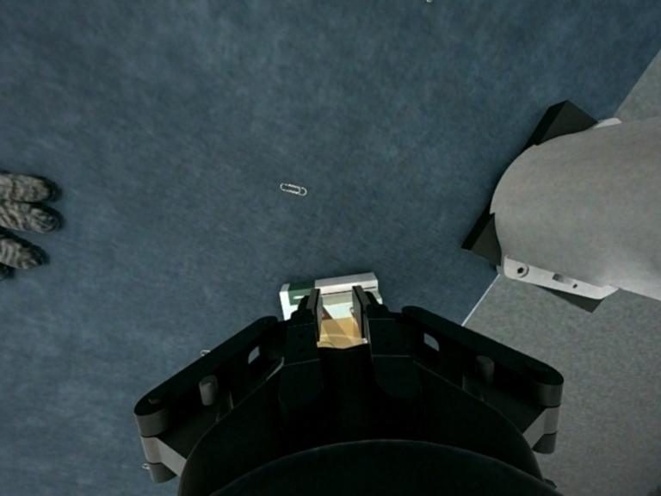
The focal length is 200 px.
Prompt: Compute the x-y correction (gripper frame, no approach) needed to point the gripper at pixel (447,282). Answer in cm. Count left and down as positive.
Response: -14.9, +2.1

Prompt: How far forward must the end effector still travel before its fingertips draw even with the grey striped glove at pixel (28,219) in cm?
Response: 6.2

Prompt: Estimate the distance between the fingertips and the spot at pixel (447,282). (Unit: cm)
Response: 18.2

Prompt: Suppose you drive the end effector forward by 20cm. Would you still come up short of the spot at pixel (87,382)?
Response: No.

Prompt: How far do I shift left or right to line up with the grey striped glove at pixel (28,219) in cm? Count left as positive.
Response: +30.4

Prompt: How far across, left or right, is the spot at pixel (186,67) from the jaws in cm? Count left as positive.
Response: +13.9

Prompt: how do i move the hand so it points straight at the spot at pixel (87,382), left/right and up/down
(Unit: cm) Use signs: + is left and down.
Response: +32.3, +15.1

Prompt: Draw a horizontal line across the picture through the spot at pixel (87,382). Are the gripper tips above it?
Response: Yes.

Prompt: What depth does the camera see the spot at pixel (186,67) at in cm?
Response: 18.6

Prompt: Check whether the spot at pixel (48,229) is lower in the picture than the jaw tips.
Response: No.

